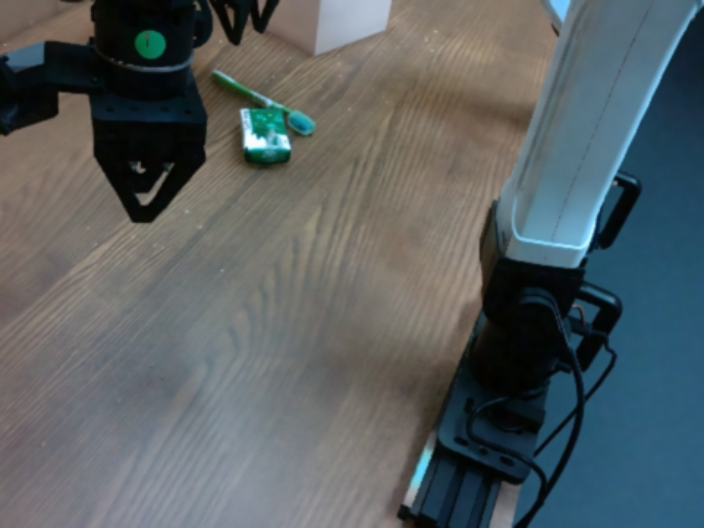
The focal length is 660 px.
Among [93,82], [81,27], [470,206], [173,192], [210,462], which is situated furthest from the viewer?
[81,27]

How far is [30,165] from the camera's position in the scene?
2.331 ft

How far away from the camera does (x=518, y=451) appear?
1.637 feet

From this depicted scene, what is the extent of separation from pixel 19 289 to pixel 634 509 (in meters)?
1.267

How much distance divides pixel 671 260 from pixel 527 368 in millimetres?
1722

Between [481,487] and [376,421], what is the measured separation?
0.312ft

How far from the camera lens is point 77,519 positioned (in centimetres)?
43.7

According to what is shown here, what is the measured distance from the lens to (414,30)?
3.750 ft

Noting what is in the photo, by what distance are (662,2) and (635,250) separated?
72.69 inches

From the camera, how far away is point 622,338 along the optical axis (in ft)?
5.716

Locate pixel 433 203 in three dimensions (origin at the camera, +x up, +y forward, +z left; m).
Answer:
(0.070, 0.772, -0.094)

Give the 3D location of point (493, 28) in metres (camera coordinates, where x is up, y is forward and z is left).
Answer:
(0.421, 1.199, -0.252)

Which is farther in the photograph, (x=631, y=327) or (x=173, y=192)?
(x=631, y=327)

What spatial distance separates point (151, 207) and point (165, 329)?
153 millimetres

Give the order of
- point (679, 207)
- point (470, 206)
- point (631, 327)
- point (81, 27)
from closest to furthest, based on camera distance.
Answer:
1. point (470, 206)
2. point (81, 27)
3. point (631, 327)
4. point (679, 207)

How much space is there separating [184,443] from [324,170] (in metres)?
0.395

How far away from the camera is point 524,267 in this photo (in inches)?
17.60

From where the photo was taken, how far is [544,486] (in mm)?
489

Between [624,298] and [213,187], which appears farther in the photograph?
[624,298]

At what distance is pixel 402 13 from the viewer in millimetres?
1190

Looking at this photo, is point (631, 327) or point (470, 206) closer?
point (470, 206)

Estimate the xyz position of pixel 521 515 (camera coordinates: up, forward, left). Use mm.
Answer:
(-494, 1320, -332)

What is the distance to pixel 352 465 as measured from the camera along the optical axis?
19.76 inches
